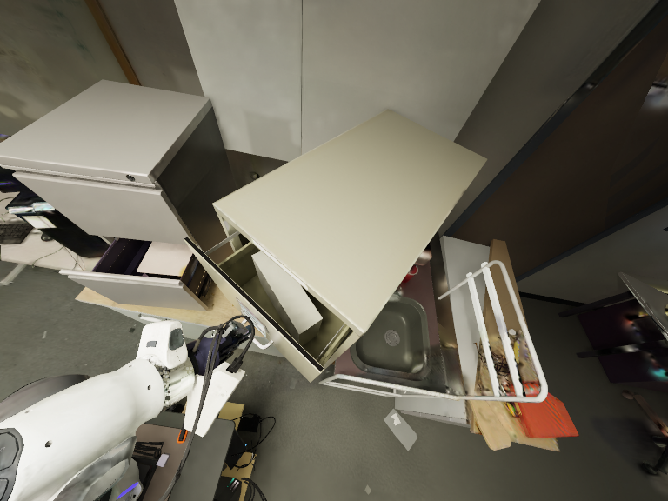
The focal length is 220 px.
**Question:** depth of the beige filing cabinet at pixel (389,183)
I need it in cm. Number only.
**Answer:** 55.2

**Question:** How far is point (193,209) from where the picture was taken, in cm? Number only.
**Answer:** 80.7

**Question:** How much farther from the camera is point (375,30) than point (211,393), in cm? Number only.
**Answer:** 28.9

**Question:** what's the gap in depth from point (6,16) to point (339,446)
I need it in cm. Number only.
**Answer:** 57.8

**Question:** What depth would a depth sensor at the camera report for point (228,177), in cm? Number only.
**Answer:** 107.8

